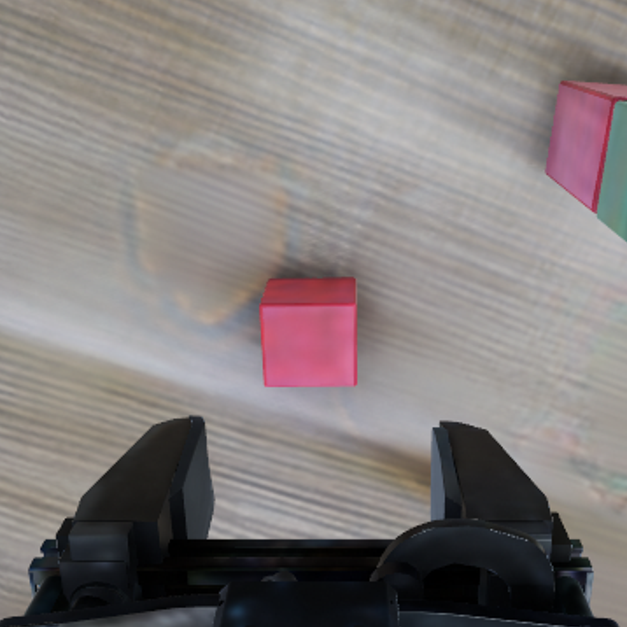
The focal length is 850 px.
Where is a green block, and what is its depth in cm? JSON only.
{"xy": [624, 197], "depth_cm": 19.8}
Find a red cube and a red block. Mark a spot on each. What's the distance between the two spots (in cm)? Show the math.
Red cube: at (321, 338), depth ≈ 26.8 cm
Red block: at (573, 125), depth ≈ 24.4 cm
Difference across the image ≈ 9.5 cm
Depth difference = 26.8 - 24.4 = 2.4 cm
Distance = sqrt(difference across the image^2 + depth difference^2) = sqrt(9.5^2 + 2.4^2) = 9.8 cm
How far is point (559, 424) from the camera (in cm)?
31.3
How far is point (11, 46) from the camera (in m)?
0.262
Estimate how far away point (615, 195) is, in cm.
20.4
